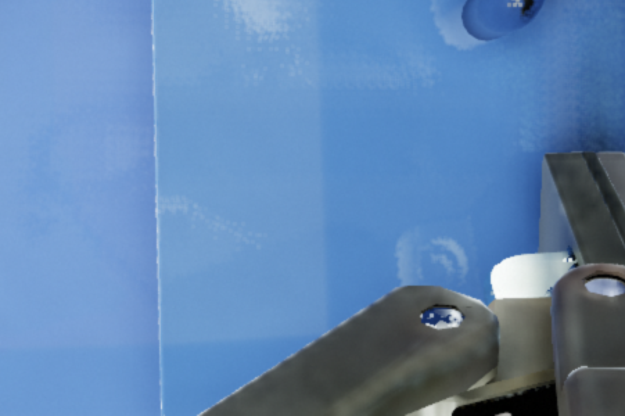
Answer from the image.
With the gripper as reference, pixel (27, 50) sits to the left.
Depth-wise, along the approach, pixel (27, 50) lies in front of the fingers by 0.050 metres.
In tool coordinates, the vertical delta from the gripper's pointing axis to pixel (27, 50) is 0.009 metres up.
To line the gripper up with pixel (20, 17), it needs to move 0.095 metres to the left.
